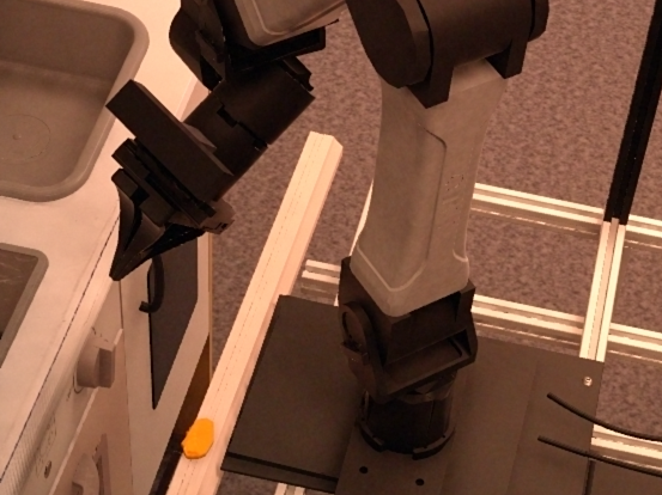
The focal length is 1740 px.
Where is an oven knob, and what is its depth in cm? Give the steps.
Position in the image: (101, 362)
Opposite edges: (95, 388), (97, 336)
Apparent size = √((97 - 95)² + (388 - 336)²) = 52 px
Real size ≈ 4.1 cm
Distance = focal length × real size / apparent size = 1740 × 4.1 / 52 = 137.2 cm
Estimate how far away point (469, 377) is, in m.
1.303
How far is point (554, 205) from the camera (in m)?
1.476
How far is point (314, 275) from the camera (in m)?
1.394
